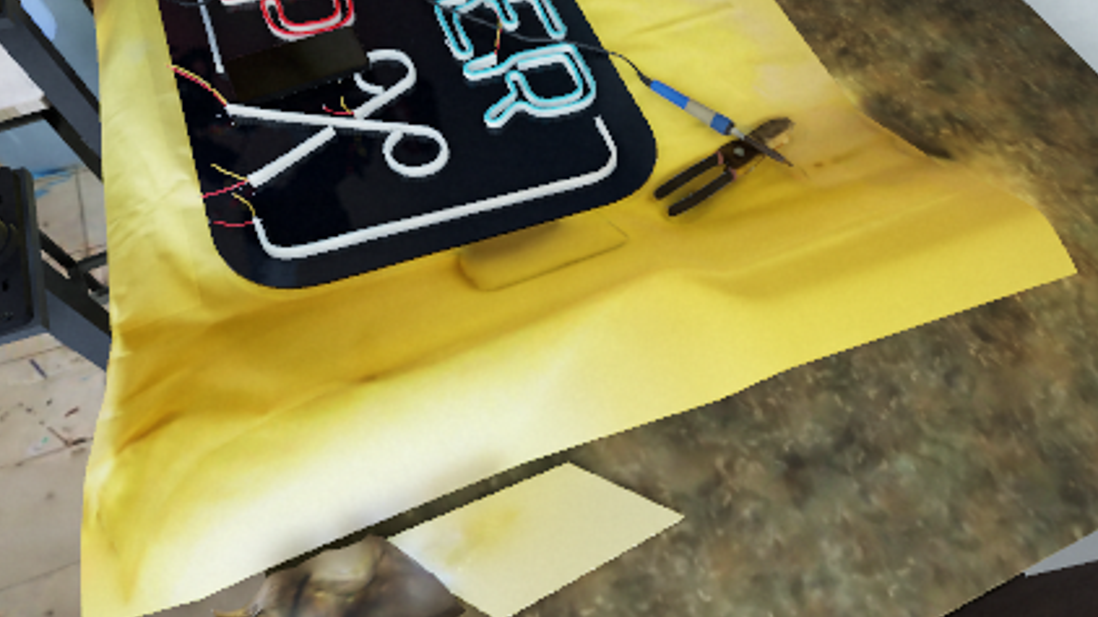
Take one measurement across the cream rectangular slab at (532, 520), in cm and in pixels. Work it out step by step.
Physical span ≈ 10.1 cm
Edge pixels: (517, 484), (560, 587)
Apparent span = √((560 - 517)² + (587 - 484)²) = 112 px
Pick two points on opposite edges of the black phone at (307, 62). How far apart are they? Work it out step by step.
Physical span ≈ 16.0 cm
Edge pixels: (231, 85), (364, 46)
Apparent span = √((364 - 231)² + (85 - 46)²) = 139 px
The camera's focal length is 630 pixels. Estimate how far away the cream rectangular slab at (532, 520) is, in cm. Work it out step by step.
Distance = focal length × physical span / apparent span = 630 × 10.1 / 112 = 56.8 cm
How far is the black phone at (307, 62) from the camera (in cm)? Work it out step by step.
Distance = focal length × physical span / apparent span = 630 × 16.0 / 139 = 72.5 cm
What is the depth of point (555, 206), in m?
0.731
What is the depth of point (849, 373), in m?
0.680
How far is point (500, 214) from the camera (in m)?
0.719
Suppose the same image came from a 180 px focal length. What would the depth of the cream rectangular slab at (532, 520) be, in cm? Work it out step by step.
Distance = focal length × physical span / apparent span = 180 × 10.1 / 112 = 16.2 cm
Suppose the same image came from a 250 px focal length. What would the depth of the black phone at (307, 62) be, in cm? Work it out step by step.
Distance = focal length × physical span / apparent span = 250 × 16.0 / 139 = 28.8 cm
